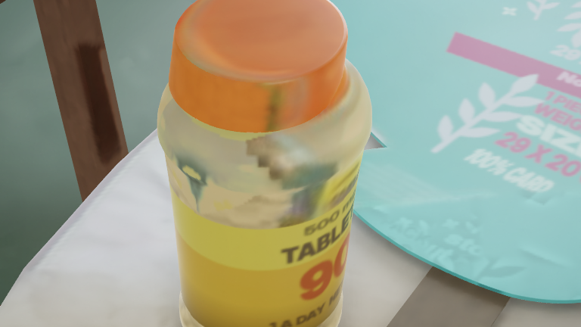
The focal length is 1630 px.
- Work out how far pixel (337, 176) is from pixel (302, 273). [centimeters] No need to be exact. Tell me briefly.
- About 3 cm, straight-line.
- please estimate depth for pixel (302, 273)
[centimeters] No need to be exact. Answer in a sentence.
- The camera is 46 cm from pixel (302, 273).
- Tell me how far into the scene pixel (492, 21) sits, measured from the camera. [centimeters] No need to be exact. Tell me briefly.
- Roughly 62 cm.
